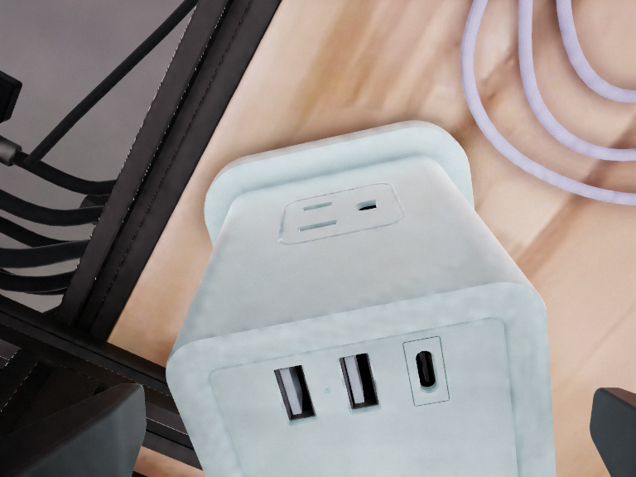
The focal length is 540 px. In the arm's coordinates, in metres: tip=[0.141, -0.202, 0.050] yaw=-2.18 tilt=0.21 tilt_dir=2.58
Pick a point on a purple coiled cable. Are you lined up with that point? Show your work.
Purple coiled cable: at (629, 199)
Spot straight below the gripper: (344, 241)
Error right in the picture ≈ 0.089 m
Error up in the picture ≈ 0.017 m
Picture right, in the arm's axes = (cos(yaw), sin(yaw)) = (cos(-2.18), sin(-2.18)) = (-0.572, -0.820)
Picture up, in the arm's axes = (-sin(yaw), cos(yaw)) = (0.820, -0.572)
Move = error right · picture right + error up · picture up = 0.089 · (-0.572, -0.820) + 0.017 · (0.820, -0.572) = (-0.037, -0.083) m
Target = tip + move = (0.141, -0.202) + (-0.037, -0.083) = (0.104, -0.285) m
Length of the move = √((-0.037)² + (-0.083)²) = 0.091 m
Lined up (within 0.02 m)? 0.091 ≥ 0.02, so no
